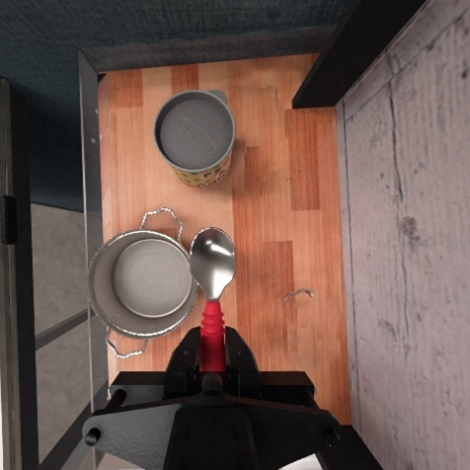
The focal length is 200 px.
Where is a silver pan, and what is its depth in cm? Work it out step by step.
Pixel: (151, 295)
Edges: (112, 237), (176, 327)
Span in pixels = sqrt((176 - 112)^2 + (327 - 237)^2) = 110 px
Actual span: about 11.0 cm
Depth = focal length * actual span / span in pixels = 200 * 11.0 / 110 = 20.0 cm
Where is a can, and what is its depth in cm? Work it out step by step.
Pixel: (190, 140)
Edges: (154, 139), (235, 139)
Span in pixels = 235 - 154 = 81 px
Actual span: about 6.7 cm
Depth = focal length * actual span / span in pixels = 200 * 6.7 / 81 = 16.5 cm
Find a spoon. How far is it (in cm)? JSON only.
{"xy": [211, 248], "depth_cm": 14.6}
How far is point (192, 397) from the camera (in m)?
0.080
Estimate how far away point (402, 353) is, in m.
0.150
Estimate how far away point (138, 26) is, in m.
0.185
